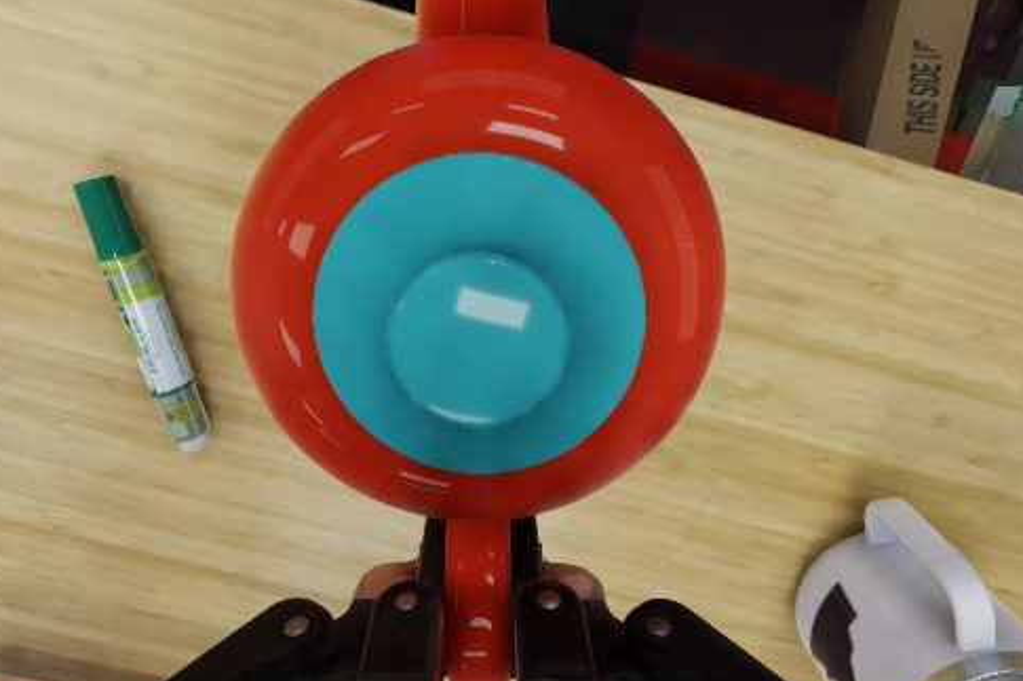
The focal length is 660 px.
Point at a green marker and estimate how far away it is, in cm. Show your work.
Location: (178, 376)
Endpoints: (123, 257), (195, 450)
Apparent size = sqrt((195 - 123)^2 + (450 - 257)^2) = 206 px
Real size: about 9.7 cm
Distance from the camera = focal length * real size / apparent size = 660 * 9.7 / 206 = 31.1 cm
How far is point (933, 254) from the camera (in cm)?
30.5
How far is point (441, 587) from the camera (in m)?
0.126
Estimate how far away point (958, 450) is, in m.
0.328
